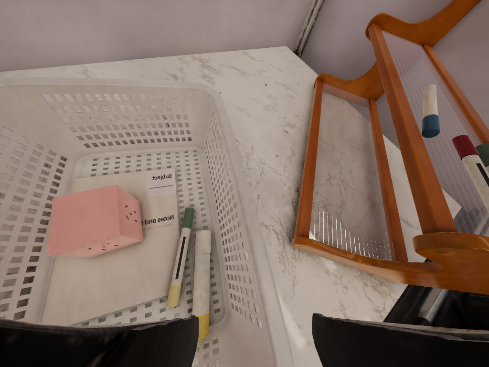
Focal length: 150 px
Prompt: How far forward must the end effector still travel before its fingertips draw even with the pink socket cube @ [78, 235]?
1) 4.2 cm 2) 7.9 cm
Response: 2) 7.9 cm

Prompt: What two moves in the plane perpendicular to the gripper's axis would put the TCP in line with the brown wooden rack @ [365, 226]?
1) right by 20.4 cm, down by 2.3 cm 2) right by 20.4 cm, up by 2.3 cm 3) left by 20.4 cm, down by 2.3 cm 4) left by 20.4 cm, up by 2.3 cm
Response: 1) right by 20.4 cm, down by 2.3 cm

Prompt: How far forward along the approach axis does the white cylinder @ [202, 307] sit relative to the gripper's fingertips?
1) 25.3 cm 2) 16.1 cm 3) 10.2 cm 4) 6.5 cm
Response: 3) 10.2 cm

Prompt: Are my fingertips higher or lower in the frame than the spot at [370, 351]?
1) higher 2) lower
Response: 1) higher

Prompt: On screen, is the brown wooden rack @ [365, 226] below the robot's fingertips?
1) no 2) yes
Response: 1) no

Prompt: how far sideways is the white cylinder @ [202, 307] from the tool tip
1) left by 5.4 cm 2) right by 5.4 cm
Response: 1) left by 5.4 cm

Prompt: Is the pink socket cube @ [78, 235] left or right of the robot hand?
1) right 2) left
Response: 2) left

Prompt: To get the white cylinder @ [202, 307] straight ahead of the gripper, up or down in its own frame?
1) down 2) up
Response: 1) down

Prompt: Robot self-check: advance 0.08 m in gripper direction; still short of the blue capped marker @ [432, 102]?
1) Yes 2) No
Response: 1) Yes

